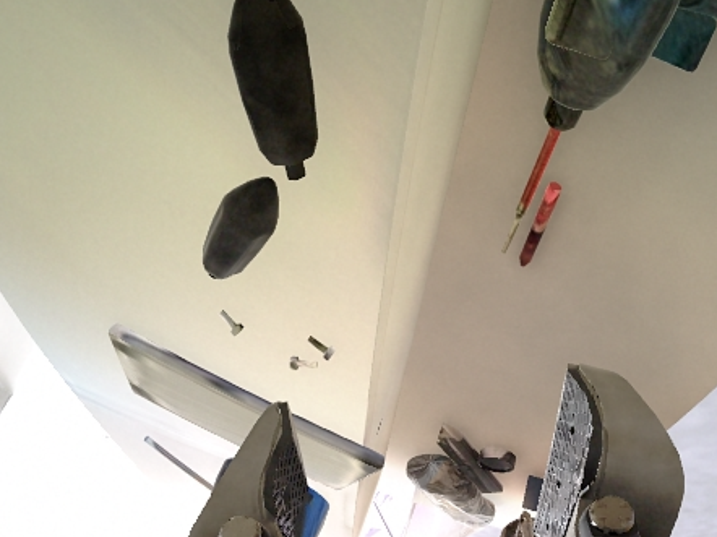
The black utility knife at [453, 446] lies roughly 17 in from the fingertips.
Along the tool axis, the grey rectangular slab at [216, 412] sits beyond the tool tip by 4 in.
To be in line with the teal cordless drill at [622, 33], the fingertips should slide 3 in to the right.
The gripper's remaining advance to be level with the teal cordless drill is 4 in.
